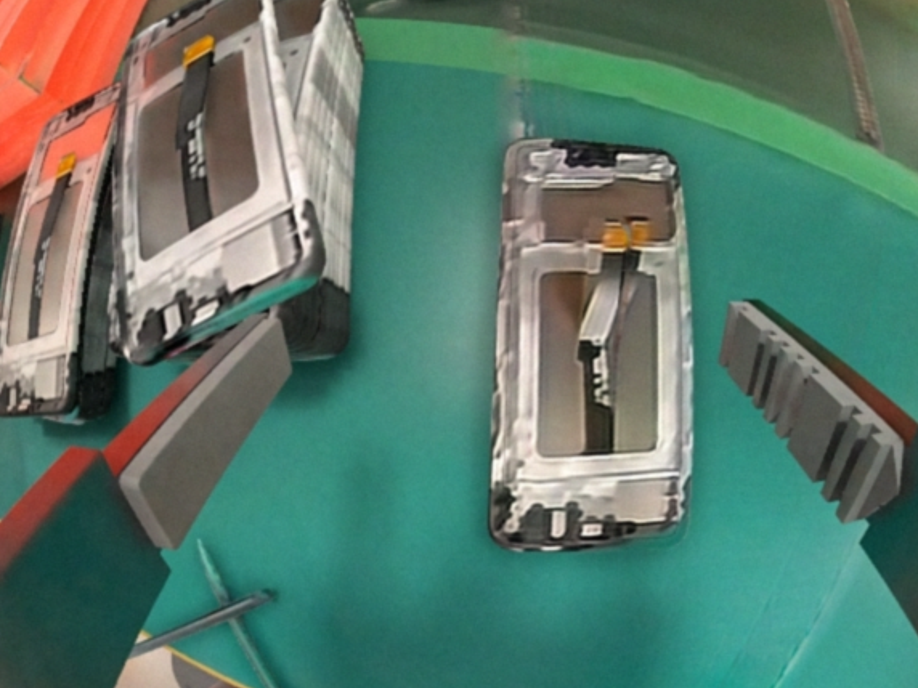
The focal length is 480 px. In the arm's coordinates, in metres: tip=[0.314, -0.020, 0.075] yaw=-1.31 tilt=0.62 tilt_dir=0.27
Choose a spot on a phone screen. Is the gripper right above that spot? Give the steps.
Phone screen: pixel (183, 80)
Spot straight below the gripper: (506, 386)
Gap right in the image ≈ -0.121 m
Gap up in the image ≈ 0.112 m
Image right, in the arm's axes = (cos(yaw), sin(yaw)) = (cos(-1.31), sin(-1.31)) = (0.258, -0.966)
Image up, in the arm's axes = (-sin(yaw), cos(yaw)) = (0.966, 0.258)
Move = gap right · image right + gap up · image up = -0.121 · (0.258, -0.966) + 0.112 · (0.966, 0.258) = (0.077, 0.146) m
New position = tip + move = (0.314, -0.020) + (0.077, 0.146) = (0.391, 0.126) m
Distance to move = √(0.077² + 0.146²) = 0.165 m
Lined up (within 0.02 m)? 0.165 ≥ 0.02, so no
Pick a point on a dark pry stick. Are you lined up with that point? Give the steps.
Dark pry stick: pixel (259, 600)
Spot straight below the gripper: (506, 386)
Gap right in the image ≈ -0.101 m
Gap up in the image ≈ -0.085 m
Image right, in the arm's axes = (cos(yaw), sin(yaw)) = (cos(-1.31), sin(-1.31)) = (0.258, -0.966)
Image up, in the arm's axes = (-sin(yaw), cos(yaw)) = (0.966, 0.258)
Move = gap right · image right + gap up · image up = -0.101 · (0.258, -0.966) + (-0.085) · (0.966, 0.258) = (-0.108, 0.076) m
New position = tip + move = (0.314, -0.020) + (-0.108, 0.076) = (0.206, 0.056) m
Distance to move = √((-0.108)² + 0.076²) = 0.132 m
Lined up (within 0.02 m)? 0.132 ≥ 0.02, so no
